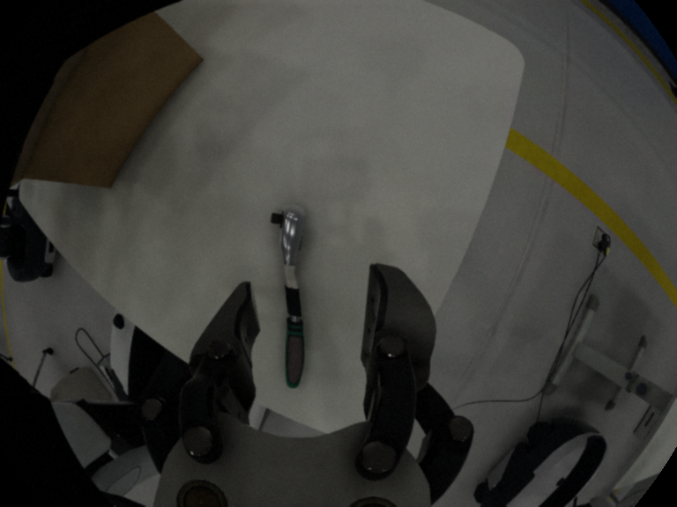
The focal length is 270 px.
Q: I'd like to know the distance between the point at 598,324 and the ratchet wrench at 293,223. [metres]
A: 1.487 metres
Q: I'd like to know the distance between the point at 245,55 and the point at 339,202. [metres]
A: 0.237 metres
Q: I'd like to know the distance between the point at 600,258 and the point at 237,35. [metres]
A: 1.494 metres
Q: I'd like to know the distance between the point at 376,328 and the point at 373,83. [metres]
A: 0.279 metres
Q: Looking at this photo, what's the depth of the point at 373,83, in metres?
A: 0.258 metres
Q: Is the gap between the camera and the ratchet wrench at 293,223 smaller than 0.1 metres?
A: No
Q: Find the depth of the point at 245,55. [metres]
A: 0.265 metres
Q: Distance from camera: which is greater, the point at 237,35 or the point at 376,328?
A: The point at 237,35
